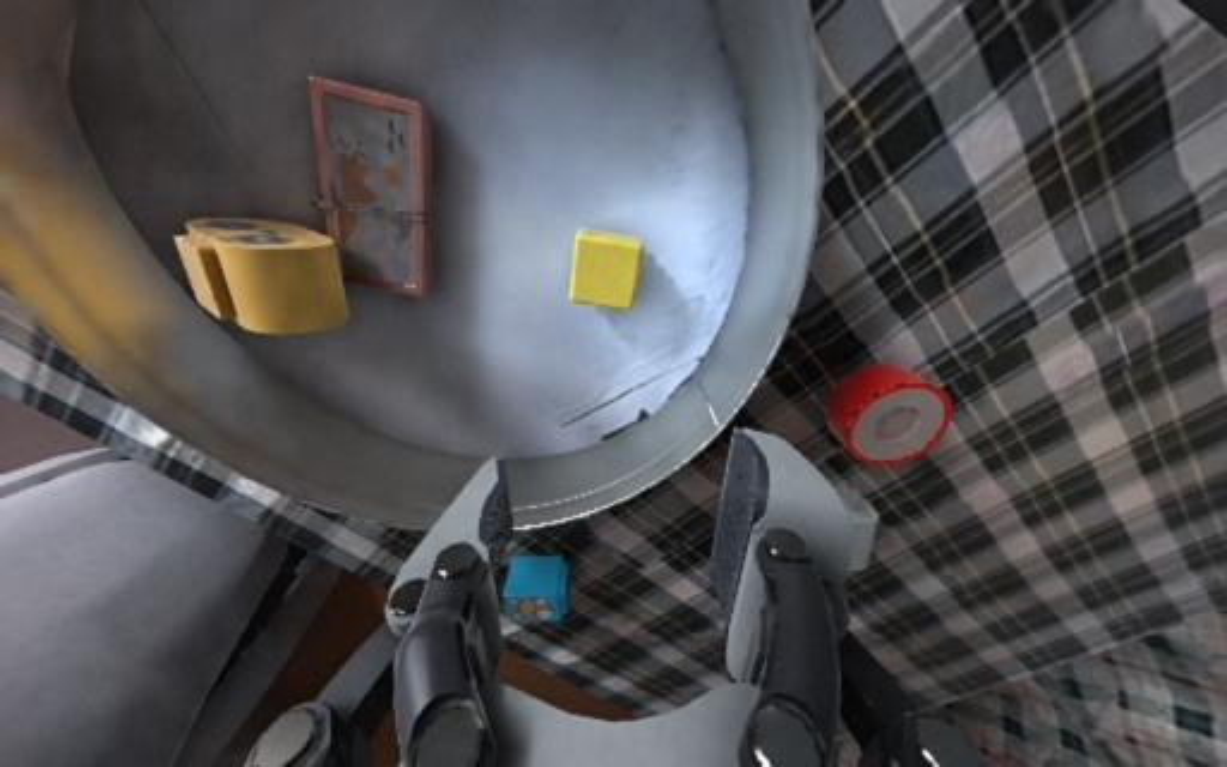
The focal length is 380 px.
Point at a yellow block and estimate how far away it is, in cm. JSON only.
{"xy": [612, 286], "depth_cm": 15.5}
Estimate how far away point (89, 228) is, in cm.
14.2
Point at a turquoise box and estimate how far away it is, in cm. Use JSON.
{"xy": [530, 588], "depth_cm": 25.7}
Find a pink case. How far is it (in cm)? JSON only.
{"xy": [355, 123], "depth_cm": 14.1}
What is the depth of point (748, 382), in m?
0.144
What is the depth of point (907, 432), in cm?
20.3
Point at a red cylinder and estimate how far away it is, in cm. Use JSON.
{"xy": [880, 399], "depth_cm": 19.0}
